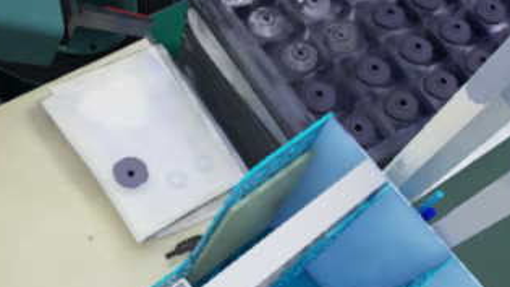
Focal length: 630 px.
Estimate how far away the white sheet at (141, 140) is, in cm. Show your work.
Actual size ~ 22.0 cm
Opposite edges: (95, 73), (190, 210)
Size in pixels = sqrt((190 - 95)**2 + (210 - 73)**2) = 167 px
Distance = focal length * actual size / size in pixels = 630 * 22.0 / 167 = 83.0 cm
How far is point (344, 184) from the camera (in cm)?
50.5
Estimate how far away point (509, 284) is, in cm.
87.7
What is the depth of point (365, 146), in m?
0.686
